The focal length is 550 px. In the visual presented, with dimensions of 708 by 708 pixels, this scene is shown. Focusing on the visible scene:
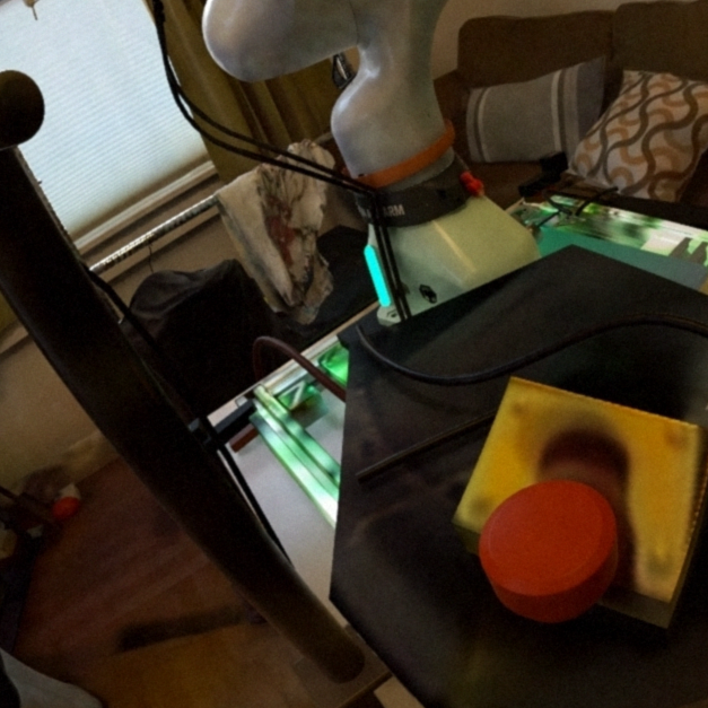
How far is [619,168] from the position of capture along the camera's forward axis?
3.764 ft

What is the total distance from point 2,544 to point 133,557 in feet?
1.789

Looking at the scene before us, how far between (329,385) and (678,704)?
0.401m

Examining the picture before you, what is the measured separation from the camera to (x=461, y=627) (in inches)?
8.11

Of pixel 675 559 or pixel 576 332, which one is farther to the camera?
pixel 576 332

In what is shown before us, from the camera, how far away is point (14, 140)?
131 mm

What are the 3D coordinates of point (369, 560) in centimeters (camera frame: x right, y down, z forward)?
(0.9, 9.9, 25.2)

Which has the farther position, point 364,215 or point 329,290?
point 329,290

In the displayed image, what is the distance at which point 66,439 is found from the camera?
1966 mm

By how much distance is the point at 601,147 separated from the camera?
122.2 cm

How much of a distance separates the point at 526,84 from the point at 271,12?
1461mm

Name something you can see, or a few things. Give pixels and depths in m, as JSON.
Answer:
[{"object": "white floral cloth", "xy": [278, 236], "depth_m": 1.113}, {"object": "wavy patterned pillow", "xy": [673, 123], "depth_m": 1.048}, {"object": "emergency stop box", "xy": [614, 545], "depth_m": 0.134}]

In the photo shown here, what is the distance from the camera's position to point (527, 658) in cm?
18.4

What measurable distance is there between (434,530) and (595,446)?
9.1cm

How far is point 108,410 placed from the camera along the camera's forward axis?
199 millimetres

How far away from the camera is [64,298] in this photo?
6.98 inches

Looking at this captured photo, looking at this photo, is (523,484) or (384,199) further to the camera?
(384,199)

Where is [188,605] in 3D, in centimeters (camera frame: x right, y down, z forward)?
(-42.3, 68.2, 132.3)
